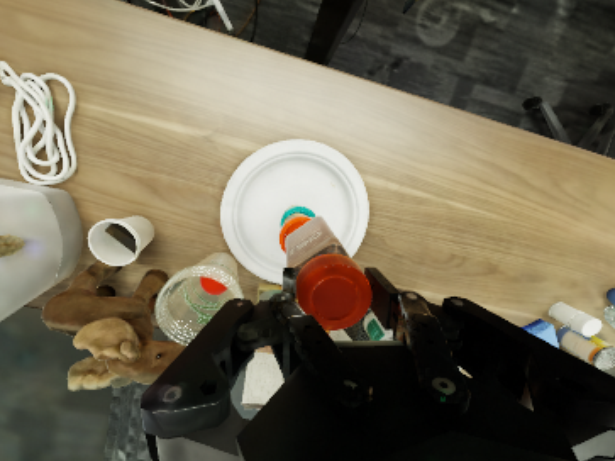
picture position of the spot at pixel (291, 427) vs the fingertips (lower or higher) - Lower.
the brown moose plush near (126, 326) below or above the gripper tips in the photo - Below.
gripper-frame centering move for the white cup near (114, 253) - 26.3cm to the left; 4.6cm down.
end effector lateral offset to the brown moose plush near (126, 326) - 19.9cm to the left.
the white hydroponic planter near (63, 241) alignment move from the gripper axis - 32.7cm to the left; 2.8cm down.
